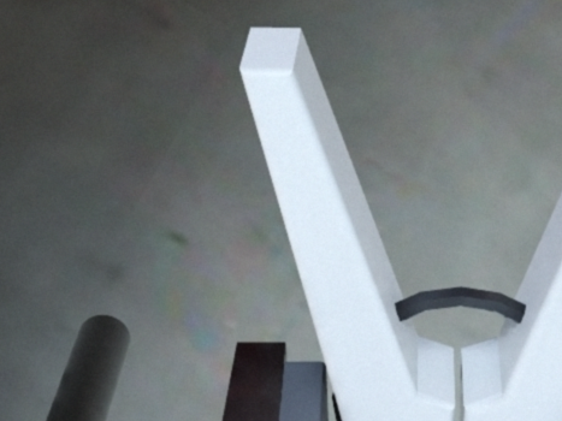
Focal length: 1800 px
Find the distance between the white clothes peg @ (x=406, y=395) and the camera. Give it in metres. Around 0.126m.
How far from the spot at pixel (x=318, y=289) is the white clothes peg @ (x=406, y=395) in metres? That's roughly 0.010m.
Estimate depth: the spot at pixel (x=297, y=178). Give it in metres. About 0.120m from the camera.
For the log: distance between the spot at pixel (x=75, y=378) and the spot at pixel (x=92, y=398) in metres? About 0.014m, straight-line.
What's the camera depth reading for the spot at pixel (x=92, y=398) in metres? The camera is 0.633m from the spot at pixel (x=92, y=398).
